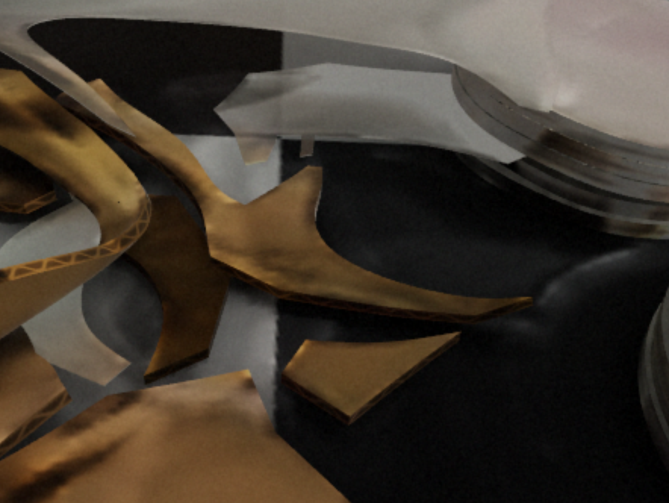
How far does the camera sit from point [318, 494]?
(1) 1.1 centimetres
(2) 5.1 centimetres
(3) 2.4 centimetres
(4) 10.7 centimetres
4
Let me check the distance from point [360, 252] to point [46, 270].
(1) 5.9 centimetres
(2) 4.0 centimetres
1
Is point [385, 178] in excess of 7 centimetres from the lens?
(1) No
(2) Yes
2
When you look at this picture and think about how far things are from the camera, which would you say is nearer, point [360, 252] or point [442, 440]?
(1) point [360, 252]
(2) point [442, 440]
2
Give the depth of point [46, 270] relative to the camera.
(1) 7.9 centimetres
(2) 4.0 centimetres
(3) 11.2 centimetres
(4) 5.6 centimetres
3
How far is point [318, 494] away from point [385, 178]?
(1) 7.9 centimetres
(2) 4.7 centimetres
1
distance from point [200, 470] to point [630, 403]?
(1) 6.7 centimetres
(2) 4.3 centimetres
1
